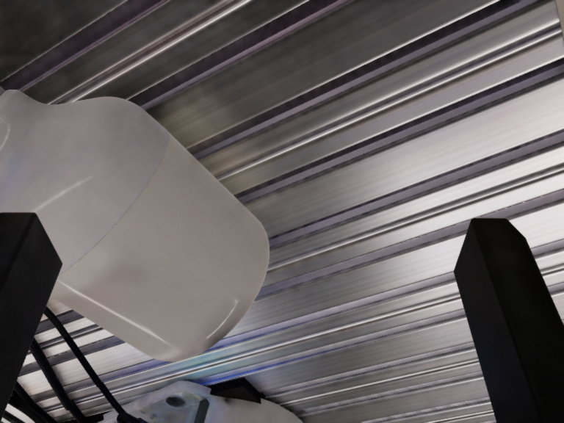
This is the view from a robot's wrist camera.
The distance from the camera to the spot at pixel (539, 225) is 30.3 cm.
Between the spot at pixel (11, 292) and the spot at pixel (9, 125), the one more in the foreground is the spot at pixel (11, 292).
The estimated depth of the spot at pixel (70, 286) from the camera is 21.8 cm.
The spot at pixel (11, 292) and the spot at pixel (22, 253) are 0.8 cm apart.
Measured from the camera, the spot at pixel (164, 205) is 21.9 cm away.
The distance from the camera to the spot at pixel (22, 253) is 9.1 cm.
